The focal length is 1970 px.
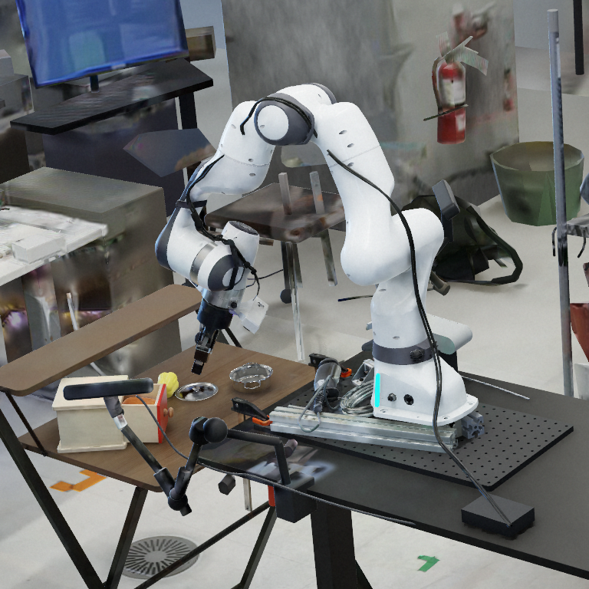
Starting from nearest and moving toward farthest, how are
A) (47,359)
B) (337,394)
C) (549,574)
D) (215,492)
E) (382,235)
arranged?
(382,235)
(337,394)
(47,359)
(549,574)
(215,492)

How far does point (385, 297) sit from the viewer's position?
3.915 metres

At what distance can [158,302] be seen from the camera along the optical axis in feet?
15.353

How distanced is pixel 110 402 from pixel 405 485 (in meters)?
0.594

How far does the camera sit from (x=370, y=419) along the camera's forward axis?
399.6 cm

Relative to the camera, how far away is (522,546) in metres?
3.558

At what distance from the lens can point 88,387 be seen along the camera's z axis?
149.40 inches

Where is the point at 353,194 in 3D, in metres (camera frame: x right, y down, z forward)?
(0.115, -0.196, 3.844)

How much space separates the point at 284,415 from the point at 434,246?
477mm

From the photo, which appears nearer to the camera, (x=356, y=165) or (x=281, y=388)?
(x=356, y=165)

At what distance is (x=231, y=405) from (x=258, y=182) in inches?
25.12

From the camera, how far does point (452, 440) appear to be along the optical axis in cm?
390.8

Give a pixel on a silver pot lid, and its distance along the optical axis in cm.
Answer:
(192, 389), 448.1 cm

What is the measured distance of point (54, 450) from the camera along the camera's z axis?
4.279 metres

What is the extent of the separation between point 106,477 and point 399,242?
83.69 inches

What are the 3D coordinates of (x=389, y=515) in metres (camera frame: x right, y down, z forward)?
(0.181, 0.419, 3.726)

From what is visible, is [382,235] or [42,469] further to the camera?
[42,469]

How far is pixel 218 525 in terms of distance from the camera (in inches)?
212.22
